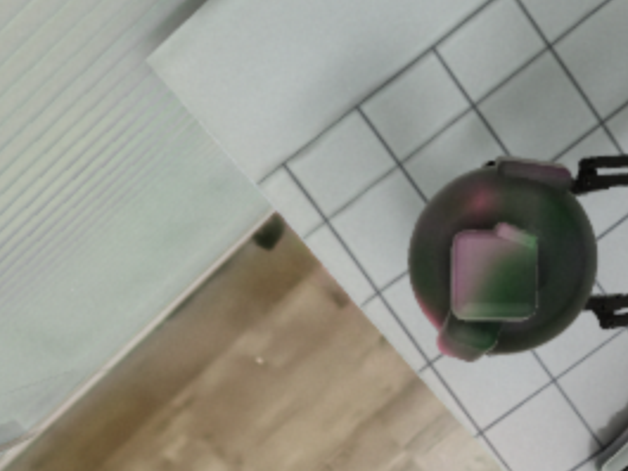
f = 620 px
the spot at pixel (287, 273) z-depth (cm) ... 125.3
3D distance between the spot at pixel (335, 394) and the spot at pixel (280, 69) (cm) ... 86.4
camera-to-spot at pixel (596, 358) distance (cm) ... 44.5
